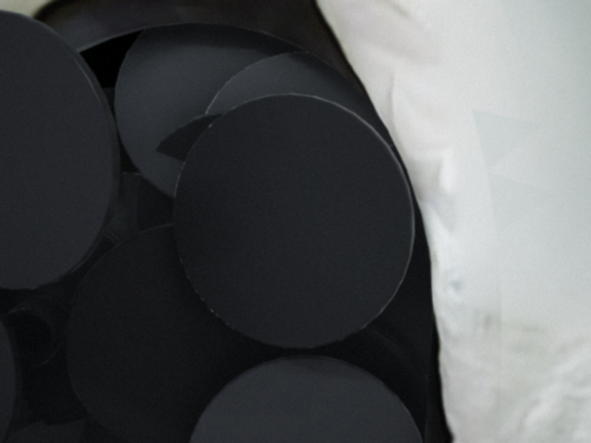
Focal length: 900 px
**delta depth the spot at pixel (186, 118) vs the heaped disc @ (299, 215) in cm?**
4.1

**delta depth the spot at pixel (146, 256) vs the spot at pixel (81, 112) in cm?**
5.7

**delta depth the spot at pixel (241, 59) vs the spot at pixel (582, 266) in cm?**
6.9

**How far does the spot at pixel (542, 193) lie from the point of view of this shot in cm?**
24.0

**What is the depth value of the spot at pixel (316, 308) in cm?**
26.5

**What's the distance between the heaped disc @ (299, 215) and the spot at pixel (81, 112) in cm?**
7.1

